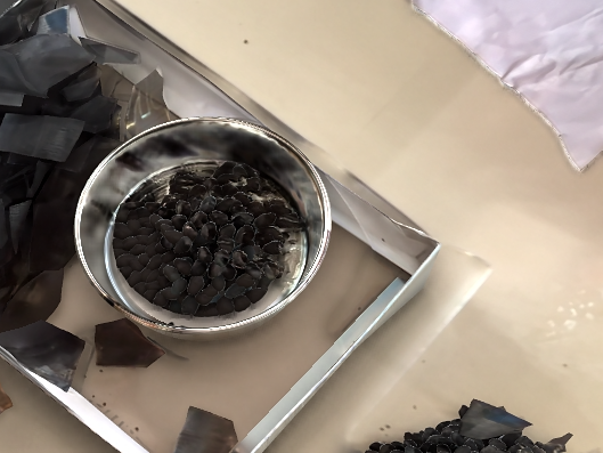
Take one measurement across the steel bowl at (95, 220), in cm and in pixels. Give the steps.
Real size ≈ 21.2 cm
Edges: (94, 171), (311, 279)
Size in pixels = √((311 − 94)² + (279 − 171)²) = 242 px
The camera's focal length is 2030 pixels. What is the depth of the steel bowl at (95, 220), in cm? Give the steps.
Distance from the camera = focal length × real size / size in pixels = 2030 × 21.2 / 242 = 177.8 cm
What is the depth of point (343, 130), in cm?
179.1
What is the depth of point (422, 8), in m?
1.848
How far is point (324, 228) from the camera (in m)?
1.684
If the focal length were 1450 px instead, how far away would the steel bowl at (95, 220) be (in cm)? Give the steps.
Distance from the camera = focal length × real size / size in pixels = 1450 × 21.2 / 242 = 127.0 cm
